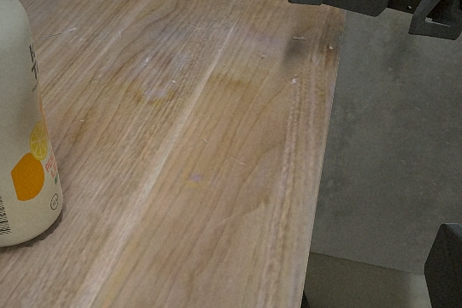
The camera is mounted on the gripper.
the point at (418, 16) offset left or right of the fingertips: right 15.2 cm
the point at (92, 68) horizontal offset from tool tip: left 9.1 cm
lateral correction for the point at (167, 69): left
